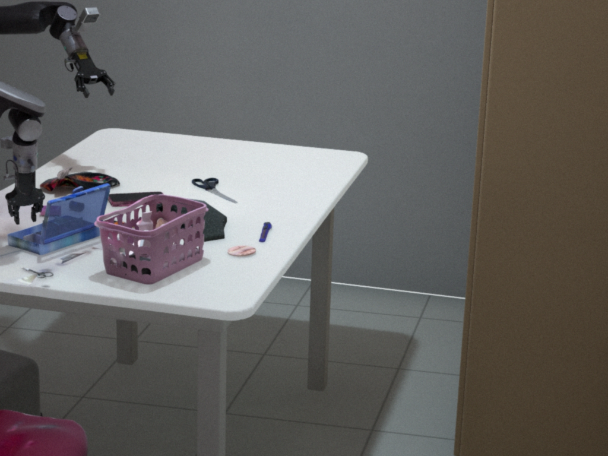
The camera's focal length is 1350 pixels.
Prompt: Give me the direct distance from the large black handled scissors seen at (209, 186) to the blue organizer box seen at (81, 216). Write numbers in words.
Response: two feet

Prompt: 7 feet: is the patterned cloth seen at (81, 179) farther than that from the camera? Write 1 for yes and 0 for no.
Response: 1

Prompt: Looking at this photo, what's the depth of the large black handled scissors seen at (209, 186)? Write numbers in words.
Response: twelve feet

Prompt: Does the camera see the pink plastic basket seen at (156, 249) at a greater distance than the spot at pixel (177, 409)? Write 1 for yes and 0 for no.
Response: 0

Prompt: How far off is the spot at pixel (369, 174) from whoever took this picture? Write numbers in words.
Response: sixteen feet

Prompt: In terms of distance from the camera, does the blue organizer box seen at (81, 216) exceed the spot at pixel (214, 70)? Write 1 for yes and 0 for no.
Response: 0

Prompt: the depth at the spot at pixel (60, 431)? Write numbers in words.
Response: nine feet

